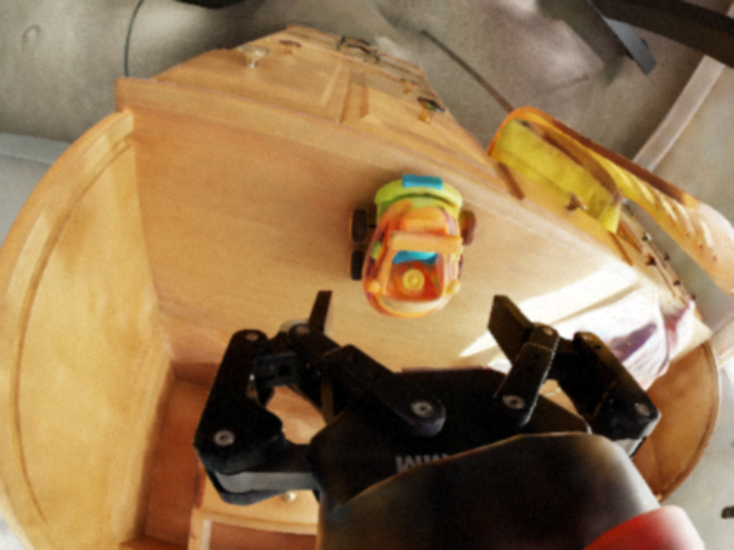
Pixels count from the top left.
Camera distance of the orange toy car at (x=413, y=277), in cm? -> 23.5 cm
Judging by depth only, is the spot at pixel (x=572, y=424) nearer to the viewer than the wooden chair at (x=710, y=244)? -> yes
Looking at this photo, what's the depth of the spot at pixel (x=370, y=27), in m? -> 0.666 m
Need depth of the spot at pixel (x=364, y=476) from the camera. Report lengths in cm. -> 6.1 cm
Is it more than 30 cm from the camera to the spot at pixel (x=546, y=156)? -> yes
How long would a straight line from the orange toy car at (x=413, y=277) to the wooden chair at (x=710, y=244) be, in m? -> 0.469 m
